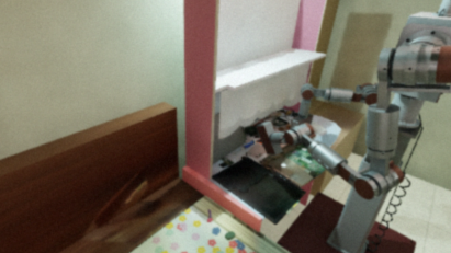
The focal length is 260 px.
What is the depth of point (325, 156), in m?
0.94
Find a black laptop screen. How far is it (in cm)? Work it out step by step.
Position in the image: (269, 191)
Opposite edges: (232, 165), (291, 209)
Span in the image = √((291 − 232)² + (209 − 165)²) = 74 px
Actual span ≈ 36.1 cm
Depth = focal length × actual span / span in the image = 260 × 36.1 / 74 = 126.8 cm
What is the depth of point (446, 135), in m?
2.25
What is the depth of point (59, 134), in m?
0.92
